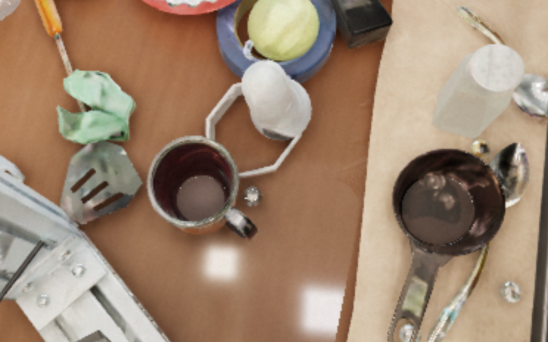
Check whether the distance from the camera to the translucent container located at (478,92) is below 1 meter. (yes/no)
yes
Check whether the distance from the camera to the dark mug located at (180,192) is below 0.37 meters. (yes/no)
no
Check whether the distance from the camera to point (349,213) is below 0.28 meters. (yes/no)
no
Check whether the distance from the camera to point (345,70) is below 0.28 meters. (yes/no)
no
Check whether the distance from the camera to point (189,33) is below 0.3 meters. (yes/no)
no
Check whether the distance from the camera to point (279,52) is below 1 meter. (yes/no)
yes
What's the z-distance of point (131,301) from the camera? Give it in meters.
0.569 meters
